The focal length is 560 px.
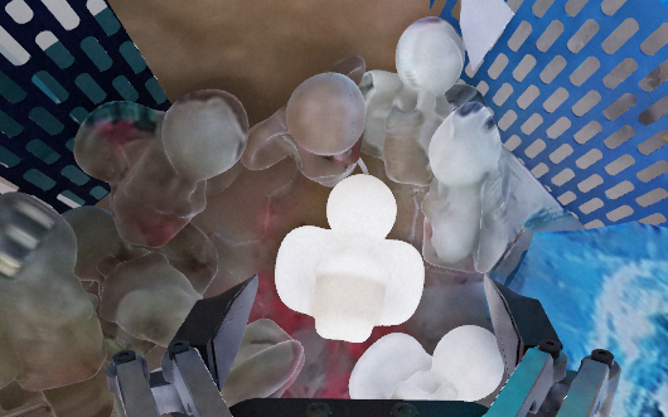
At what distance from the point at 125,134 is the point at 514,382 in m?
0.284

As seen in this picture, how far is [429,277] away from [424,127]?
0.349 feet

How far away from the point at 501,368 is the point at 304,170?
0.179 meters

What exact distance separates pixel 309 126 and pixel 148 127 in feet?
0.318

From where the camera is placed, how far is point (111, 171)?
35.1 centimetres

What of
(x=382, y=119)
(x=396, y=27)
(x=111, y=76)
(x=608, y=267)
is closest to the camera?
(x=608, y=267)

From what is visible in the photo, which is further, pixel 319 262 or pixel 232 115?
pixel 319 262

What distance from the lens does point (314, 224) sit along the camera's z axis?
39.7 centimetres

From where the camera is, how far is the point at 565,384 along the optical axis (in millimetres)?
141

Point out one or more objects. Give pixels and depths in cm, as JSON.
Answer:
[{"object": "blue plastic basket", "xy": [245, 22], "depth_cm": 30.1}]

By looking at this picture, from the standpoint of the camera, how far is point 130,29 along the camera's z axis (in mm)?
272

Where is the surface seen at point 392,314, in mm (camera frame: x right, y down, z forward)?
(39, 71, 366)

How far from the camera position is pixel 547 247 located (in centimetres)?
35.1

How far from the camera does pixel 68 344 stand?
0.319m

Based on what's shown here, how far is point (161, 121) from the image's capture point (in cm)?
33.4

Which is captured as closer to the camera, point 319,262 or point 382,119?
point 319,262

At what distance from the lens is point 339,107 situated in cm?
30.3

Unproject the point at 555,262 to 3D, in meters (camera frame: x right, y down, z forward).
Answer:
(0.138, 0.034, 0.335)
